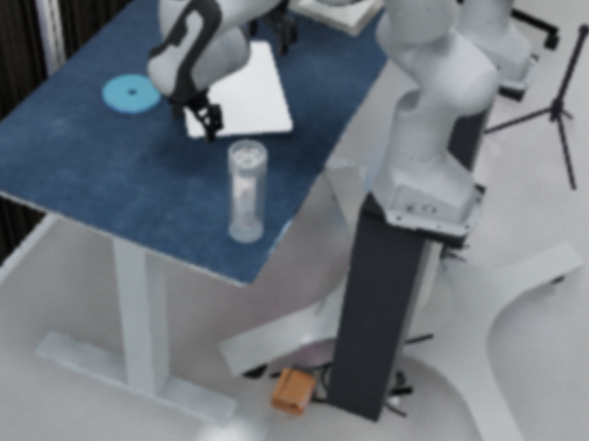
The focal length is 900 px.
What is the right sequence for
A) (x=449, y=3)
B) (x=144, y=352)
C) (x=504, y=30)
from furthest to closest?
(x=144, y=352)
(x=504, y=30)
(x=449, y=3)

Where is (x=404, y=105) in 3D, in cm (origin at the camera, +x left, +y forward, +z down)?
(-19.3, 158.5, -20.4)

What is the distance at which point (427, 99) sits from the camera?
1.50 metres

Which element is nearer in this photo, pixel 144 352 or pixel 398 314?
pixel 398 314

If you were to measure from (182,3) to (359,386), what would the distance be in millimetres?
1033

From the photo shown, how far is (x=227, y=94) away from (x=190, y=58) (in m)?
0.45

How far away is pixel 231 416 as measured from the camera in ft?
7.34

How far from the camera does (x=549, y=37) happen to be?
3342 millimetres

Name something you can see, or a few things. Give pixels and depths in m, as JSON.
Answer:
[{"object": "blue round disc", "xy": [120, 94], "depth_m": 1.899}, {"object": "clear cylinder", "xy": [246, 182], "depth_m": 1.552}]

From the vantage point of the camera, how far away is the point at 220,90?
1.93 metres

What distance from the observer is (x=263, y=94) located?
1.93 metres

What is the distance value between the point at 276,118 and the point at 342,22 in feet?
1.31

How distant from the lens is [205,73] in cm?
154.2

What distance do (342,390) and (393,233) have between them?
1.972ft

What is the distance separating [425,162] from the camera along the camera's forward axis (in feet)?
5.35

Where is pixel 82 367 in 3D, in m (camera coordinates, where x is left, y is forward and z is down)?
(0.498, 2.283, 0.351)

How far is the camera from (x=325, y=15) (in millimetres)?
2158

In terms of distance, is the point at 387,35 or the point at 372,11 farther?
the point at 372,11
